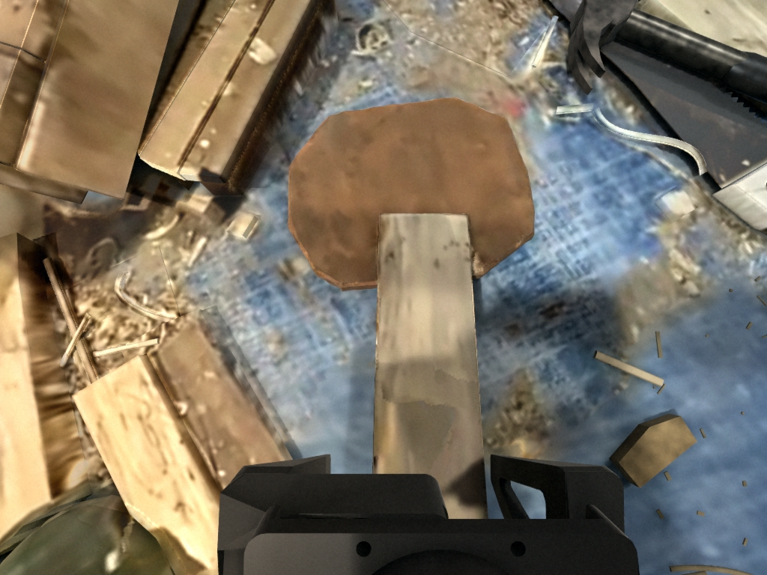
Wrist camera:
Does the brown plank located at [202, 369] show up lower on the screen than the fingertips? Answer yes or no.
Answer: No.
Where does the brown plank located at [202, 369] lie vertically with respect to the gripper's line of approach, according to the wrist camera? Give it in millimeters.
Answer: 41 millimetres up.
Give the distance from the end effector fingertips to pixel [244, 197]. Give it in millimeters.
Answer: About 243 millimetres.
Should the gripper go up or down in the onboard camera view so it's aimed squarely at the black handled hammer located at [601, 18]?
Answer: Up.
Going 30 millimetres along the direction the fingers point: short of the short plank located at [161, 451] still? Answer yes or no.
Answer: Yes.
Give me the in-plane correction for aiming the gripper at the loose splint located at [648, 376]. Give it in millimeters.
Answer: 183 millimetres right, 34 millimetres up.
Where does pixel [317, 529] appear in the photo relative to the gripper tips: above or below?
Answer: Below.
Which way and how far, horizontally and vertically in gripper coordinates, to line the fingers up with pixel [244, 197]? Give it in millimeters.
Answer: 133 millimetres left, 178 millimetres up.
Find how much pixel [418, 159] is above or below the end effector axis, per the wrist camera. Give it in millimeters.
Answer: 204 millimetres up.
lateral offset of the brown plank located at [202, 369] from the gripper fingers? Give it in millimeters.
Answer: 146 millimetres left.
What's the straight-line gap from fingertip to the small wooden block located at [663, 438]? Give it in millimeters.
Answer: About 188 millimetres.
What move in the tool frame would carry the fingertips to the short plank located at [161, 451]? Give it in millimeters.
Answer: 165 millimetres left, 11 millimetres down, 42 millimetres forward.
